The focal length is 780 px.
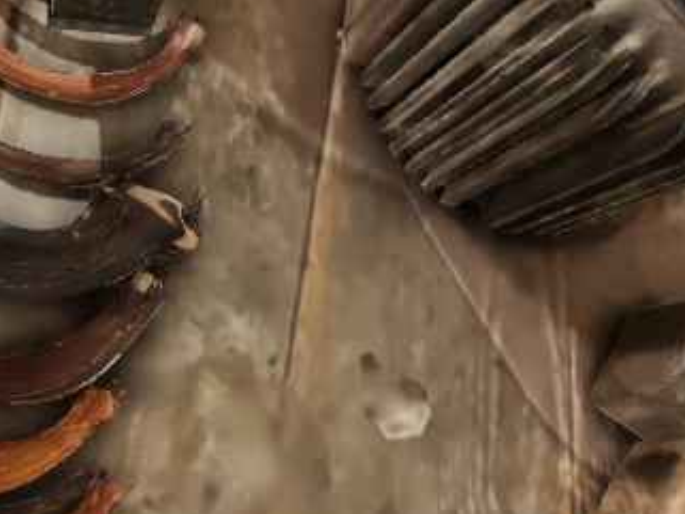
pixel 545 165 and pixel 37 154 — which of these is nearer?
pixel 37 154

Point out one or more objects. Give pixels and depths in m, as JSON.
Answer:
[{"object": "grey finned motor stator", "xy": [583, 7], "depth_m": 0.214}]

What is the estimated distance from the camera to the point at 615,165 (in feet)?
0.80

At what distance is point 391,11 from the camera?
269mm

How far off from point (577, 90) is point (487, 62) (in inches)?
1.43

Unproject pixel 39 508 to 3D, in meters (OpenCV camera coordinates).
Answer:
(-0.087, 0.072, 0.220)

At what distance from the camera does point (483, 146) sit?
0.27 m

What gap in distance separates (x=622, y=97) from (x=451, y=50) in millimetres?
62

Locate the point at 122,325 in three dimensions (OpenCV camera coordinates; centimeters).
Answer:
(-6.8, 2.1, 23.8)

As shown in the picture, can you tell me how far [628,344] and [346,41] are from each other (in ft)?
0.53

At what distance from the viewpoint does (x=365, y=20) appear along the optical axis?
0.28 m

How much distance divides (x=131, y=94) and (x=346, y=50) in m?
0.09

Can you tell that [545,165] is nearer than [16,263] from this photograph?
No

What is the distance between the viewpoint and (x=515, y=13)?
0.22 m

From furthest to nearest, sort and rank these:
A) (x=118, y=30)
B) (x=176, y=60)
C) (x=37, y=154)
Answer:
1. (x=176, y=60)
2. (x=37, y=154)
3. (x=118, y=30)

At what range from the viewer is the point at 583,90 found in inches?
8.73

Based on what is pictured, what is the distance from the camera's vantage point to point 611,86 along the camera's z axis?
0.23 metres

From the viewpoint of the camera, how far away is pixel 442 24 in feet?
0.86
